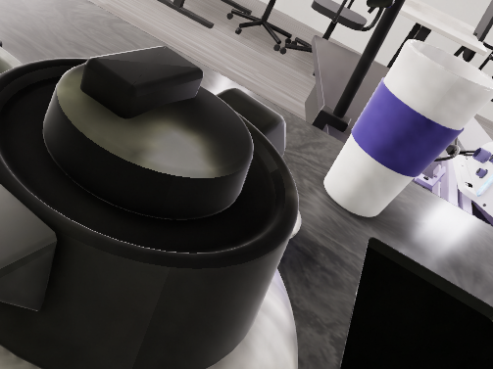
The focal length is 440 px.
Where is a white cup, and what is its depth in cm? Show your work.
Pixel: (419, 122)
Edge pixels: (364, 108), (438, 155)
Apparent size = sqrt((438 - 364)^2 + (155 - 108)^2) = 88 px
True size ≈ 7.9 cm
Depth = focal length * true size / apparent size = 440 * 7.9 / 88 = 39.5 cm
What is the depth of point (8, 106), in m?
0.11
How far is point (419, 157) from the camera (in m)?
0.40
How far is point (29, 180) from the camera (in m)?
0.10
